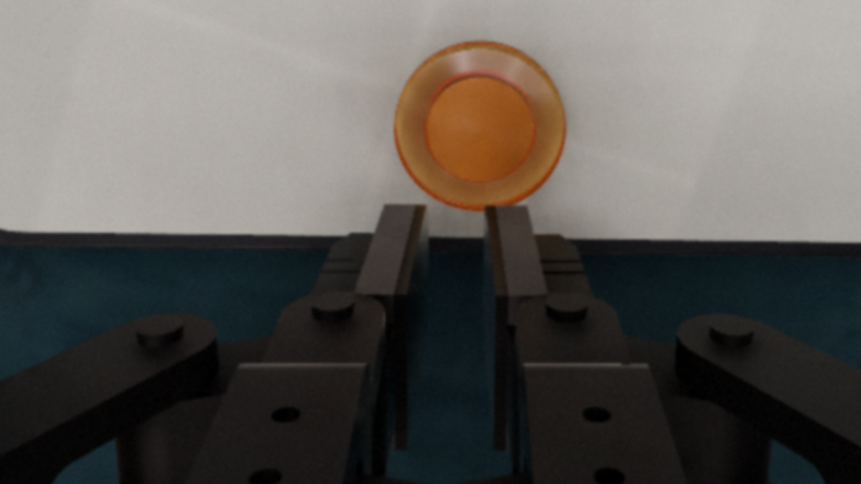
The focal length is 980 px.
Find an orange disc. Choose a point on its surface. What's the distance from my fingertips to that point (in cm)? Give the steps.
Where the fingertips would meet: pixel (454, 279), depth ≈ 15.4 cm
Orange disc: pixel (506, 144), depth ≈ 16.6 cm
Forward = object depth - fingertip depth = 16.6 - 15.4 = 1.2 cm
Right of the fingertips ≈ 0.8 cm
Down from the fingertips ≈ -2.1 cm
Total distance = √(forward² + right² + down²) = √(1.2² + 0.8² + (-2.1)²) = 2.5 cm
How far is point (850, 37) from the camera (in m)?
0.17
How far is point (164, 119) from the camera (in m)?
0.17
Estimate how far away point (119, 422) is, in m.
0.10
